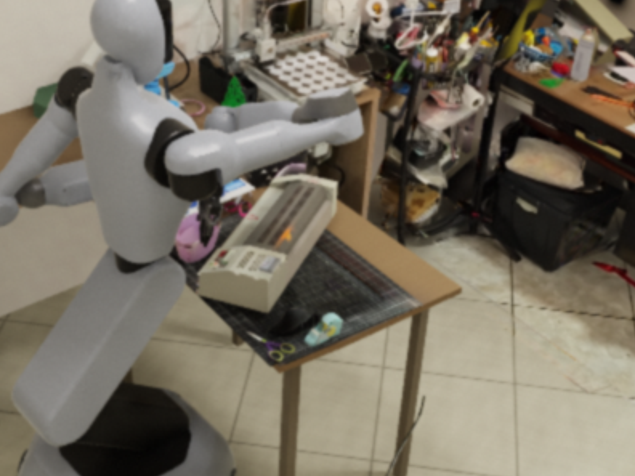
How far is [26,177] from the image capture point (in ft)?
8.472

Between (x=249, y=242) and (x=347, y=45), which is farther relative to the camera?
(x=347, y=45)

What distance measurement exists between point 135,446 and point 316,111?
3.350ft

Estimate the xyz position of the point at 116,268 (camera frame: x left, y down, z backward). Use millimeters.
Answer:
(474, 72, -2605)

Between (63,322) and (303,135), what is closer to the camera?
(303,135)

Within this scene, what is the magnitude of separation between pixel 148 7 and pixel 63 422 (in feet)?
3.250

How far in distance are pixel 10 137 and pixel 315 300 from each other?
115.7 cm

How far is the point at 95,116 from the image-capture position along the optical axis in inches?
92.66

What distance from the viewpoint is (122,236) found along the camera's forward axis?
2.483m

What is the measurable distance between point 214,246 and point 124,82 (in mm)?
674

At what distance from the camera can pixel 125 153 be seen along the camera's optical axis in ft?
7.601

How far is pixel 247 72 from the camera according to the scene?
356.1 cm

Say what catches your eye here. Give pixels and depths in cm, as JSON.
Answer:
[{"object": "black cutting mat", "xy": [334, 273], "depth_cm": 281.7}, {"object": "printer", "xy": [315, 4], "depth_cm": 367.3}]

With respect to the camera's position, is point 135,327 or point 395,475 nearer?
point 135,327

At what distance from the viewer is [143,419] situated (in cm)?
279.2

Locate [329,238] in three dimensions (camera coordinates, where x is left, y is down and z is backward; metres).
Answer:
(-0.032, 0.000, -2.951)

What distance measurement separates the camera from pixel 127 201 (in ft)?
7.859

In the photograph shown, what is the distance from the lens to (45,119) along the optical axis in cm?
254.7
